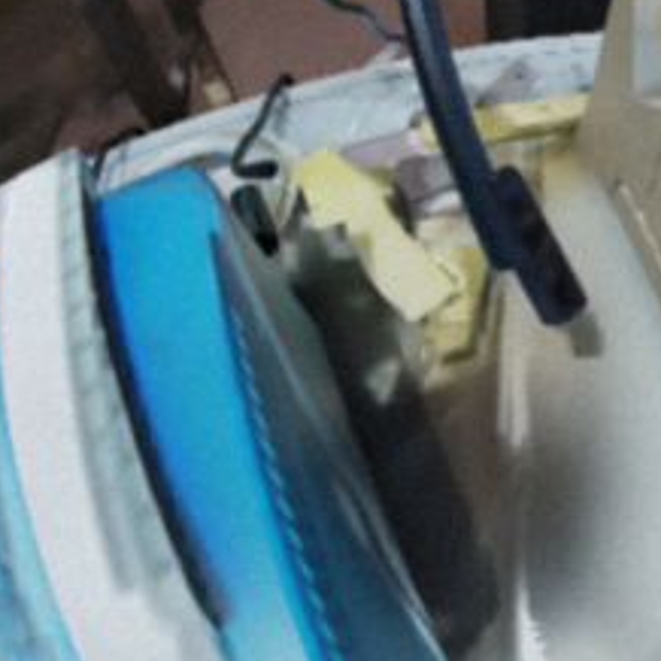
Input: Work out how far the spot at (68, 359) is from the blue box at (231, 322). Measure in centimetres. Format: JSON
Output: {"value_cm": 3.7}
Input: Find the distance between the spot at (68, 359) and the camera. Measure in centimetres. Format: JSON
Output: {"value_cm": 10.8}
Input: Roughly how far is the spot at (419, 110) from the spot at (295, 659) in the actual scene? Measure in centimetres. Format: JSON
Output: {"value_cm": 23.8}
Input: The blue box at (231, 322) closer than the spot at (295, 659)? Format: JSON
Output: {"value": false}
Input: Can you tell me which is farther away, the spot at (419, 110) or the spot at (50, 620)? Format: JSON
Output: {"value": "spot at (419, 110)"}
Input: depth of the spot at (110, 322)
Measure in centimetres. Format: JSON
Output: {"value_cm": 11.4}
